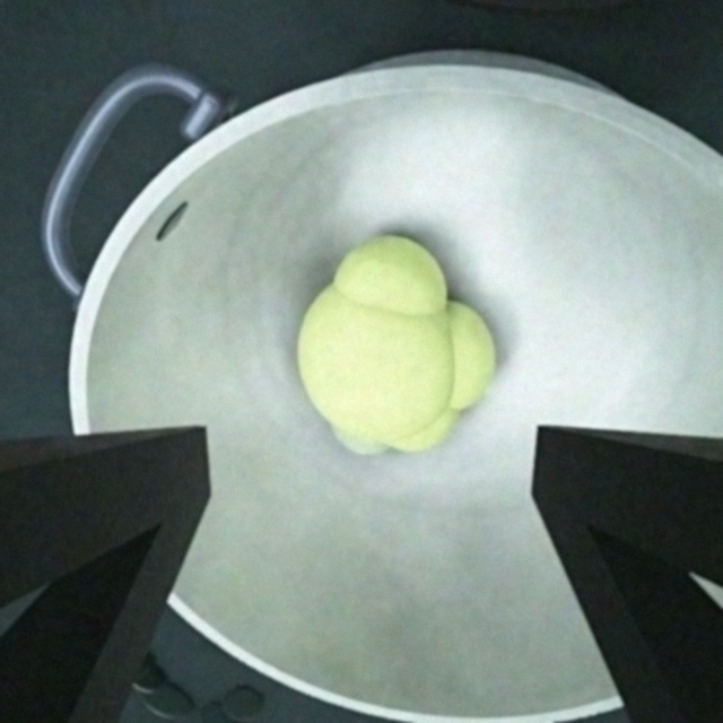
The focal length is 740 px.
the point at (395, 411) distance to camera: 0.148 m
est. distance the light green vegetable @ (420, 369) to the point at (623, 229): 0.049 m
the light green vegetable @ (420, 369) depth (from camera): 0.144 m
